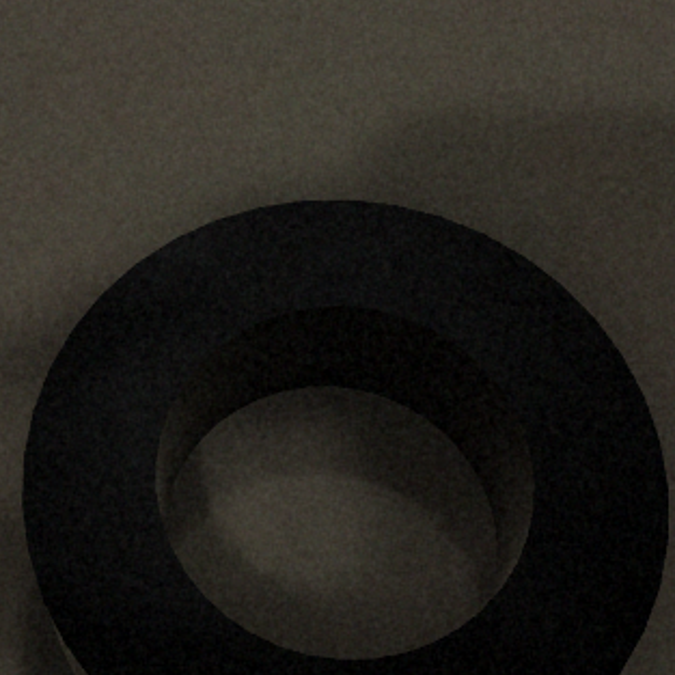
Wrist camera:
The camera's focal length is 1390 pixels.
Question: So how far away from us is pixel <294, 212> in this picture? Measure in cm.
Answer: approx. 13.7 centimeters

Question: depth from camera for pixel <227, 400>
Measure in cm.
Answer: approx. 14.2 centimeters

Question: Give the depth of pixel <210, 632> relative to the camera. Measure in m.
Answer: approx. 0.117 meters

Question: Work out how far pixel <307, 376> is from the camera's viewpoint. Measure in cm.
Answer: approx. 14.6 centimeters

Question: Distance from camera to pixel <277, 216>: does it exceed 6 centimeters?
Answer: yes

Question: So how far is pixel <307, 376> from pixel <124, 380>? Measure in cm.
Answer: approx. 2.5 centimeters

